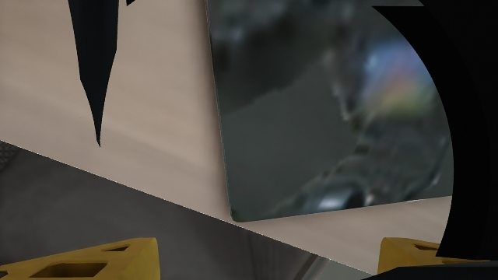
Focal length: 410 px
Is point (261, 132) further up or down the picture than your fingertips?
Point (261, 132) is further up in the picture.
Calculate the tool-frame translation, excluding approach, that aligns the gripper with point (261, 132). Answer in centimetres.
You'd move 0.3 cm right and 2.6 cm down.
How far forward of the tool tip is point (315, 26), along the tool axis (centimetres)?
14.7 cm or so.
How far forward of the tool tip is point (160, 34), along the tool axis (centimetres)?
14.8 cm or so.
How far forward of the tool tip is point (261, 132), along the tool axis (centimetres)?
15.5 cm or so.
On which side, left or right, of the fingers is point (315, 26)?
Right.
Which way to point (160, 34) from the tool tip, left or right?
Left!
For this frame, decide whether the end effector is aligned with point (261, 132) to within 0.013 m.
no
